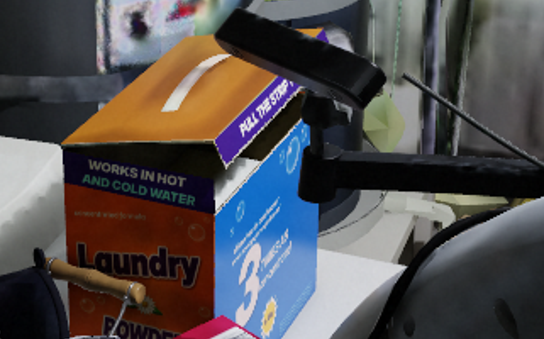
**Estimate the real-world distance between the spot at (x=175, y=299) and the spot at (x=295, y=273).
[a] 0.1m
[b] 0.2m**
b

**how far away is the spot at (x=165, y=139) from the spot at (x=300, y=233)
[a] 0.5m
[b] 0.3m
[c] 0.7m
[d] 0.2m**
b

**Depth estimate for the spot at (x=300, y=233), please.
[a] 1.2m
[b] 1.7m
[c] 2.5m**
b

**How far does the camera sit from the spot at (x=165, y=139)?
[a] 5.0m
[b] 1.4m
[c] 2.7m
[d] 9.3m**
b

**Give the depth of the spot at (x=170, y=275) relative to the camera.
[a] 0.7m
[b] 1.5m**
b

